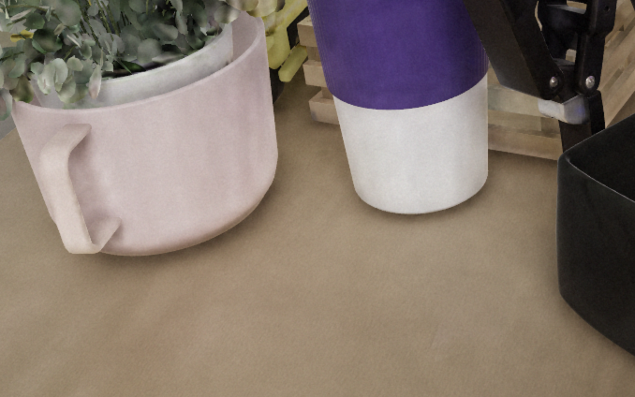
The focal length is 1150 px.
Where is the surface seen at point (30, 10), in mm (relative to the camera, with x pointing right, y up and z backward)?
(-114, 75, -459)

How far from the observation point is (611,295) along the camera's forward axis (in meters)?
0.434

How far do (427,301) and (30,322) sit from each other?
18.0 cm

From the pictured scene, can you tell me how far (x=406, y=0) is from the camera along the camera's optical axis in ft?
1.577

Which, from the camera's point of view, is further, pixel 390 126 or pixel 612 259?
pixel 390 126

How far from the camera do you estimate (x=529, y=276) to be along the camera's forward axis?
49.2 cm

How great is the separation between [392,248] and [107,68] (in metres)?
0.153

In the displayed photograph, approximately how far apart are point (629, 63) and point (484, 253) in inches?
6.91

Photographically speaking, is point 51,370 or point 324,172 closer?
point 51,370

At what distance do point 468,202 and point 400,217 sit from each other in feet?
0.112

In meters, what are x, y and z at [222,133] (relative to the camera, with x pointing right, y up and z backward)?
(-0.043, 0.030, -0.521)

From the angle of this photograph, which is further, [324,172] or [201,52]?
[324,172]

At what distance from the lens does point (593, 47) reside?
17.86 inches

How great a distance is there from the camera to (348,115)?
1.743 ft

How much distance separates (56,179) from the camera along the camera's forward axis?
483mm

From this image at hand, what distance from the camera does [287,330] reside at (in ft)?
1.597

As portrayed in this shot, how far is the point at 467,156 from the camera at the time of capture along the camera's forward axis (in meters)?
0.536
